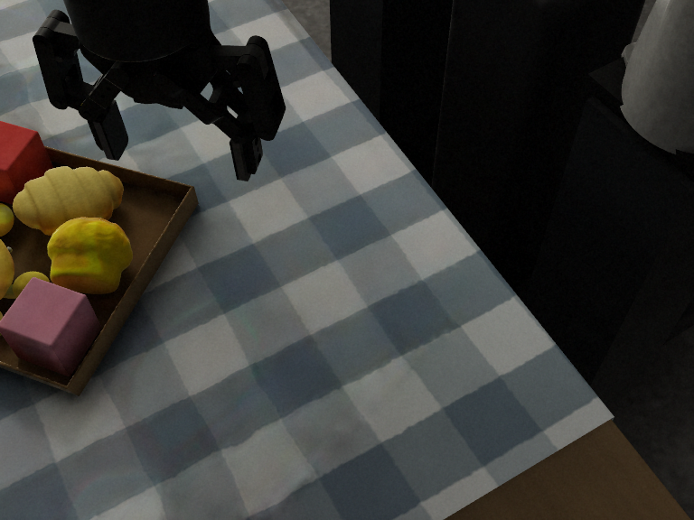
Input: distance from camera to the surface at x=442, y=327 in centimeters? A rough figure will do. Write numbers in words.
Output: sixty-seven centimetres
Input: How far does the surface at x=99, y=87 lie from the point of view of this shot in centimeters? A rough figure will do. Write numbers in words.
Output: forty-nine centimetres
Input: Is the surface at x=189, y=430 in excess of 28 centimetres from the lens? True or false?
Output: true
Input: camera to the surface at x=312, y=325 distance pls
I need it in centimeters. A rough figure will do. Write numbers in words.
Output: sixty-seven centimetres
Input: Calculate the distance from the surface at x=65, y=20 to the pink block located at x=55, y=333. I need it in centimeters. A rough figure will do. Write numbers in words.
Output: twenty-three centimetres
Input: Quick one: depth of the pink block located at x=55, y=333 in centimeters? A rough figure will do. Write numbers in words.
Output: sixty-one centimetres
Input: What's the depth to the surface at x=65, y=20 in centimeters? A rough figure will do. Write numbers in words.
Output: forty-nine centimetres
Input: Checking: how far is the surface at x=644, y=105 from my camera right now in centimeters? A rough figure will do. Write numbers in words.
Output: seventy-six centimetres
